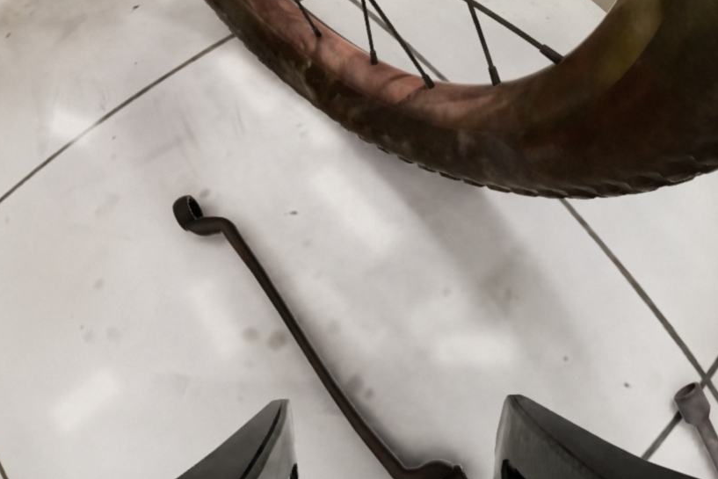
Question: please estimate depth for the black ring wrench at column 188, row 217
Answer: 253 mm from the camera.

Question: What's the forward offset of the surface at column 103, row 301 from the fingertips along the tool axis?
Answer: 165 mm from the fingertips.

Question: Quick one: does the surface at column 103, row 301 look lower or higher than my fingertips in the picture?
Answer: The surface at column 103, row 301 is higher in the picture.

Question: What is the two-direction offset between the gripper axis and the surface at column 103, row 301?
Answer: The alignment correction needed for the surface at column 103, row 301 in the gripper frame is 163 mm left and 63 mm down.

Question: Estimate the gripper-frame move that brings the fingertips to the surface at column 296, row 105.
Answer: I'd say 46 mm left, 45 mm up and 248 mm forward.

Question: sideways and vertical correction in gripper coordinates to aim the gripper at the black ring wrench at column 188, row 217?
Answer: To line the gripper up with the black ring wrench at column 188, row 217 in its own frame, it should move 102 mm left and 13 mm down.

